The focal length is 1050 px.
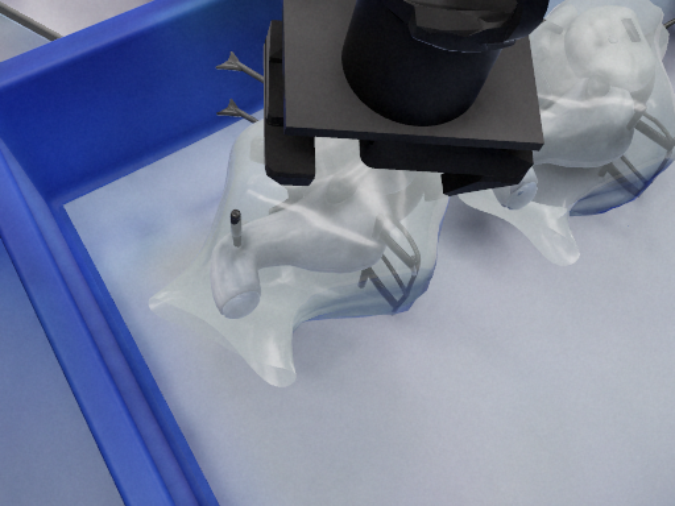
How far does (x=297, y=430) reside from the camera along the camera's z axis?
496 millimetres

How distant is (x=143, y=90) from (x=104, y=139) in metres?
0.04

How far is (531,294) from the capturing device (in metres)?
0.53

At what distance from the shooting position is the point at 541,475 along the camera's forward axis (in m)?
0.48

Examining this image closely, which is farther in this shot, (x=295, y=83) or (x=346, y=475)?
(x=346, y=475)

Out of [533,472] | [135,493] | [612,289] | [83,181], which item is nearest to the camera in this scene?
[135,493]

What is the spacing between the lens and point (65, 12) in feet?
2.18

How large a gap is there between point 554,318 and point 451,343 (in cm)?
5.4

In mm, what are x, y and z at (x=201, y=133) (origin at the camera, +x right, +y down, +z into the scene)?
(-78, -68, 598)

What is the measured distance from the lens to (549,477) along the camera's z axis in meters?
0.48

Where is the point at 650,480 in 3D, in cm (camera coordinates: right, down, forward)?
(14.2, 10.3, 47.5)

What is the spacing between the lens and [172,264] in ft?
1.80

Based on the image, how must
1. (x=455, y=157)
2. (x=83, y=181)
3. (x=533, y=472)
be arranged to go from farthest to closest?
(x=83, y=181)
(x=533, y=472)
(x=455, y=157)

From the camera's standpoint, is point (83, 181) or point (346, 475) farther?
point (83, 181)

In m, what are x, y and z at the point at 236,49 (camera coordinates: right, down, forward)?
(-0.055, -0.111, 0.571)

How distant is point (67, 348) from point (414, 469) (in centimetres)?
16.6

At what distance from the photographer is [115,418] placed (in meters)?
0.41

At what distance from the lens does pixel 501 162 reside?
428 millimetres

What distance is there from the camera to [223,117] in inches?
23.61

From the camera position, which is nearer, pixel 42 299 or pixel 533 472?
pixel 42 299

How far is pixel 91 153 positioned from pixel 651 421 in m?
0.32

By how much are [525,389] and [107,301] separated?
21.6 cm

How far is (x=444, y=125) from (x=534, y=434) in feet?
0.54
